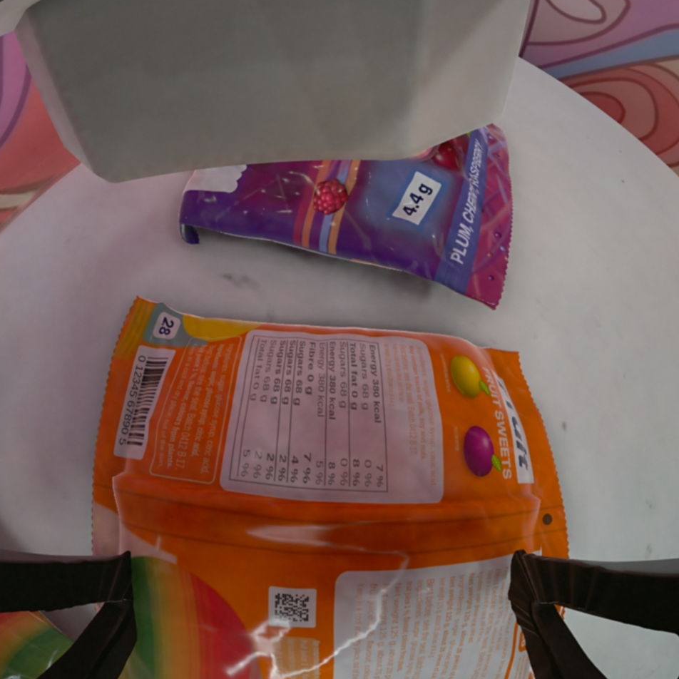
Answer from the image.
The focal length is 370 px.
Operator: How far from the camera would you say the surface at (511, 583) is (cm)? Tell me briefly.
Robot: In this image, the depth of the surface at (511, 583) is roughly 7.6 centimeters.
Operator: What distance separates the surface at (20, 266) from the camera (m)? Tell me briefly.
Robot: The surface at (20, 266) appears at a camera distance of 0.152 meters.
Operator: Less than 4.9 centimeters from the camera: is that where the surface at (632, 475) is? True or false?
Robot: false
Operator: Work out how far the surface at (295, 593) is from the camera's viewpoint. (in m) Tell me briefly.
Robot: Measured from the camera, the surface at (295, 593) is 0.072 meters away.
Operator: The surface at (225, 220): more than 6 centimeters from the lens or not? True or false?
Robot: true
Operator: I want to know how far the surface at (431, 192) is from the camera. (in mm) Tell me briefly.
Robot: Measured from the camera, the surface at (431, 192) is 121 millimeters away.
